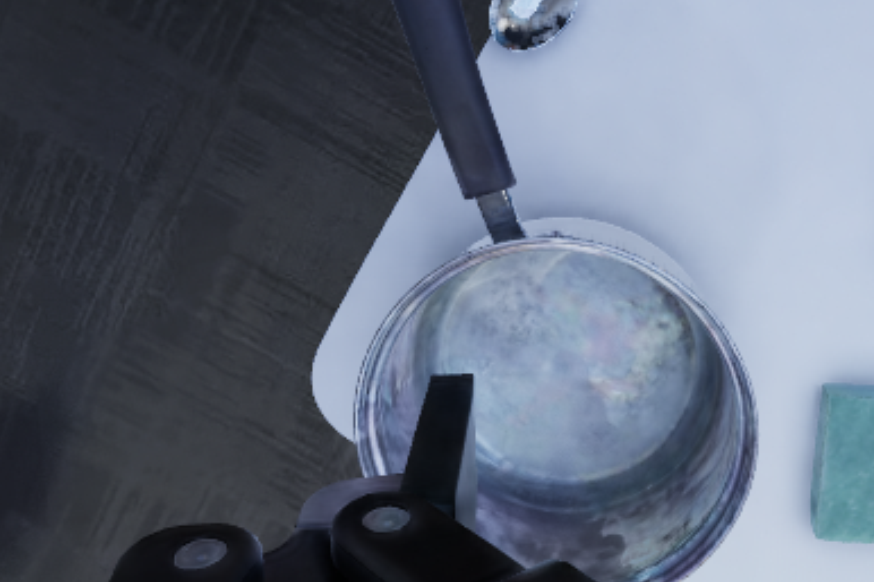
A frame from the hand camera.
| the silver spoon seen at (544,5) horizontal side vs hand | left |
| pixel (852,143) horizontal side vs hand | right |
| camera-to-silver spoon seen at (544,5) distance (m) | 0.490 |
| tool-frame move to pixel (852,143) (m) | right by 0.114, down by 0.025 and forward by 0.338 |
